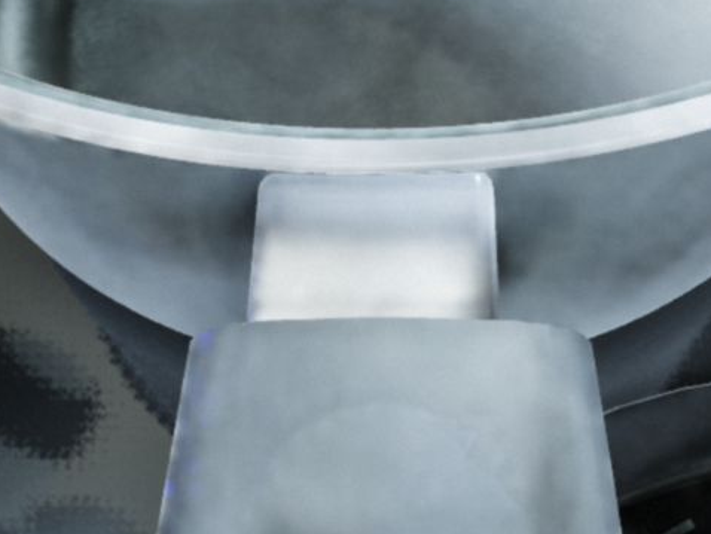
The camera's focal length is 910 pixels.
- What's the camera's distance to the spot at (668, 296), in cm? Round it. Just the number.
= 14
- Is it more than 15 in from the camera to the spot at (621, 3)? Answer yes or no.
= no
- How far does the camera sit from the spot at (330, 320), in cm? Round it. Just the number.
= 8
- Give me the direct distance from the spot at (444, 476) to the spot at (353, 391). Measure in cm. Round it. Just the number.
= 1
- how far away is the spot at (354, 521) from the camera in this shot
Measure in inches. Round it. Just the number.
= 3
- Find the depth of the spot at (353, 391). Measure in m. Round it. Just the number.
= 0.07
